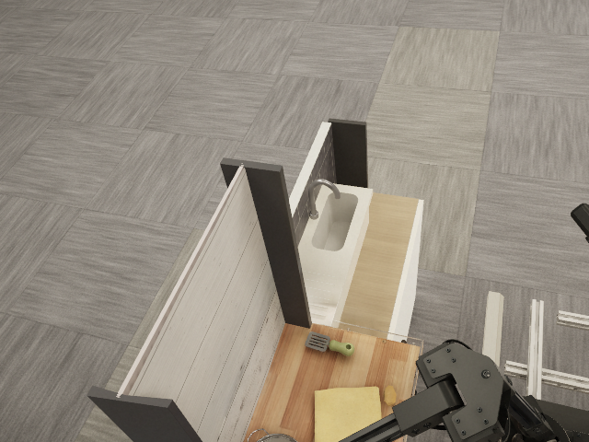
Looking at pixel (x=2, y=391) and pixel (x=395, y=191), the one further back is pixel (x=395, y=191).
Looking at pixel (x=176, y=234) and pixel (x=151, y=160), the one further back is pixel (x=151, y=160).
Measured from the camera, pixel (x=67, y=202) is 2.21 m away.
